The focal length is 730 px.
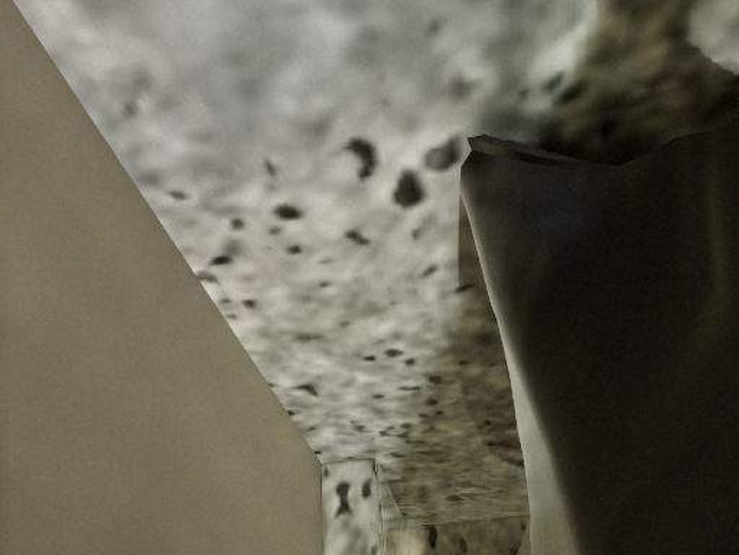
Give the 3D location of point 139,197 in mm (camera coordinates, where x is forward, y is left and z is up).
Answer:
(121, 38, 13)

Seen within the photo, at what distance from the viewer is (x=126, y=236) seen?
0.373 feet

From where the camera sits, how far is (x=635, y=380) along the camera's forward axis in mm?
83

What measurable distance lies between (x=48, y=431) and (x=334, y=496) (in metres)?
0.16

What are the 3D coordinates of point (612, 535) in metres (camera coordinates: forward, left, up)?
(0.082, -0.027, -0.029)

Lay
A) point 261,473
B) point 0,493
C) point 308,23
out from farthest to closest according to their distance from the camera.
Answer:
point 261,473
point 308,23
point 0,493

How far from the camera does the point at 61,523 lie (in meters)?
0.09

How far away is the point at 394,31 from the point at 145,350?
0.201ft

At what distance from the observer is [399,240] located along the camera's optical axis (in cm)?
13.8

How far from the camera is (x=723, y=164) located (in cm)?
7.2

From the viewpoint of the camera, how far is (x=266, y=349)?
172 mm

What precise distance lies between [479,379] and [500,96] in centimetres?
10.3

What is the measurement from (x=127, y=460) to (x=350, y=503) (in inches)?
5.54

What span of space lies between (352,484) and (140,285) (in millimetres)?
140

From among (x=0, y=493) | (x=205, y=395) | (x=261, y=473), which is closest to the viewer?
(x=0, y=493)

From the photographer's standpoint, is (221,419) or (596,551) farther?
(221,419)

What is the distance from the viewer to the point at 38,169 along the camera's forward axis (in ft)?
0.30

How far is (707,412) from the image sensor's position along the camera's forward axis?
0.251 feet

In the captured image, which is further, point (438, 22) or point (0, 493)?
point (438, 22)

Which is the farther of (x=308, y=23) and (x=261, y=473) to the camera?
(x=261, y=473)

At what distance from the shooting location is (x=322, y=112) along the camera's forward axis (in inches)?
4.27

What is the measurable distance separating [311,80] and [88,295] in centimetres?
4.3

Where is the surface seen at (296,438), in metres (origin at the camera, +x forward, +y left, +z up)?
(0.214, 0.021, -0.047)
